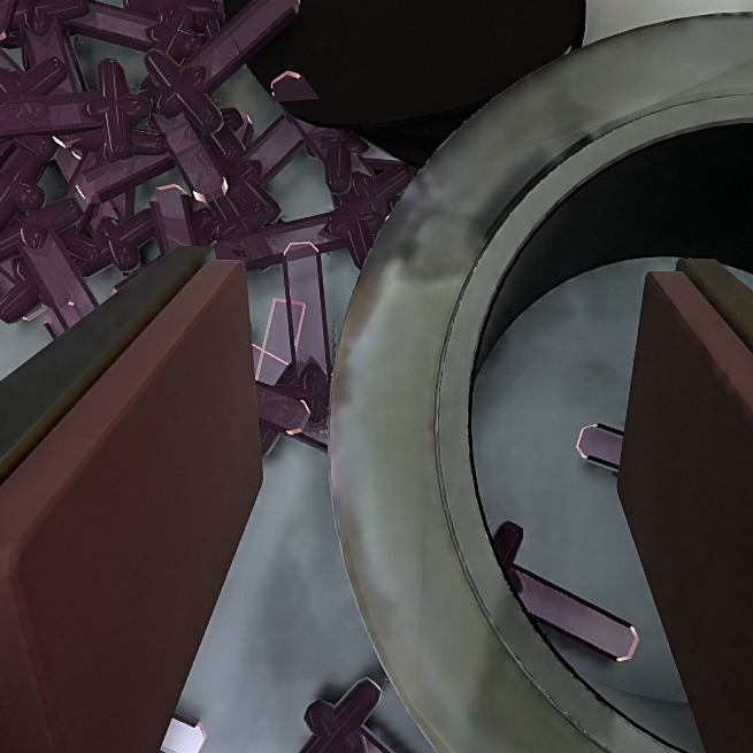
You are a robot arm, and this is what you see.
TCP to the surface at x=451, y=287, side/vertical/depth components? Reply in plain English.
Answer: Estimate: 0.1 cm right, 0.2 cm up and 2.0 cm forward.
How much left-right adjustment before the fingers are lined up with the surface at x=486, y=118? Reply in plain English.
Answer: Probably 0.5 cm right.
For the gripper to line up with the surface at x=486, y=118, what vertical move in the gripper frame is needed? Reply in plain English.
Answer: Looks like 1.9 cm up.
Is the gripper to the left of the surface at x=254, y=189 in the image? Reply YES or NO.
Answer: NO
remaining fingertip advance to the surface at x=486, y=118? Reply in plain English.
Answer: Something like 3.3 cm.
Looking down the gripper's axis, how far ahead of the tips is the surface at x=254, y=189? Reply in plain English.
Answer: Roughly 7.0 cm ahead of the tips.
